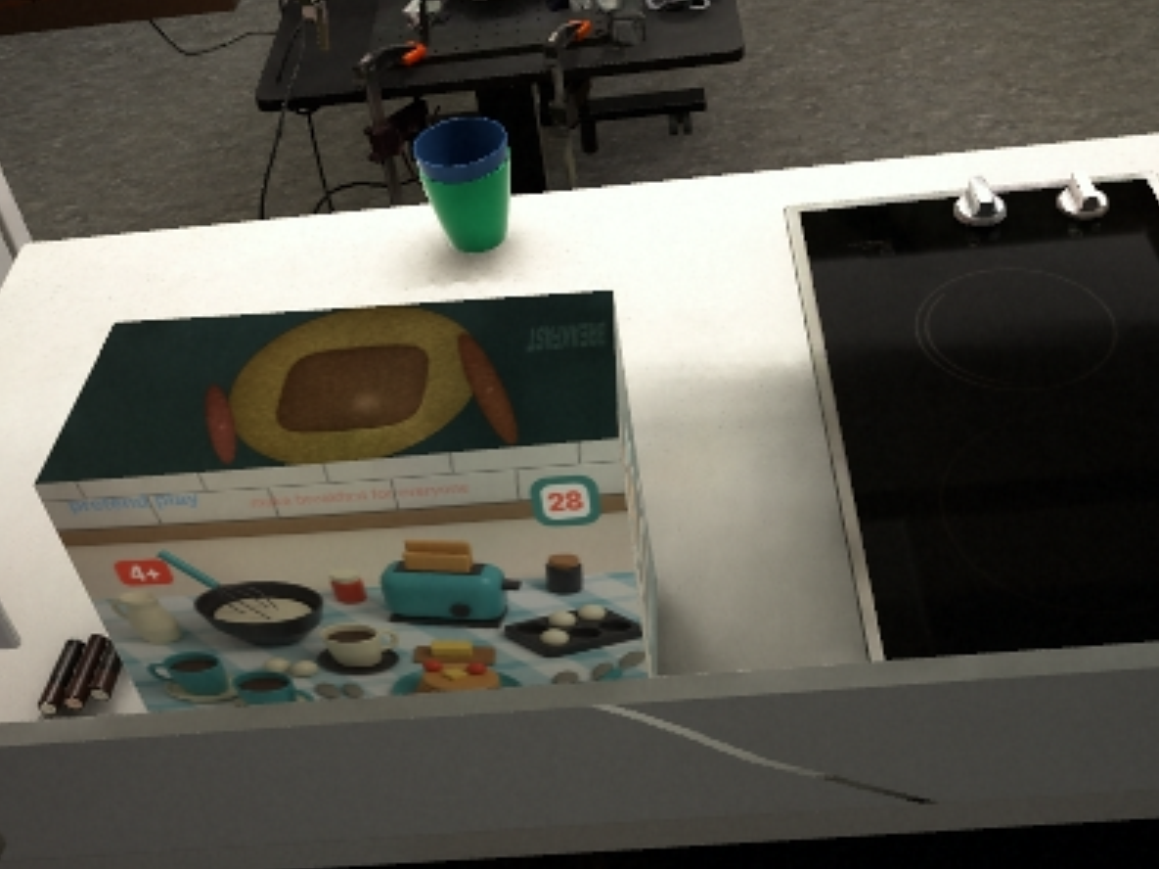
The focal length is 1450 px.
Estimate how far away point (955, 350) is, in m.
1.052
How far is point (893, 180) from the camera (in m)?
1.243
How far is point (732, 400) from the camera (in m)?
1.048
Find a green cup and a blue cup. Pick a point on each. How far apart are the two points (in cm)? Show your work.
Green cup: pixel (462, 204), depth ≈ 118.6 cm
Blue cup: pixel (473, 157), depth ≈ 124.0 cm
Offset in the image plane ≈ 4.5 cm
Depth offset = 124.0 - 118.6 = 5.4 cm
Distance = √(offset in the image plane² + depth offset²) = √(4.5² + 5.4²) = 7.0 cm
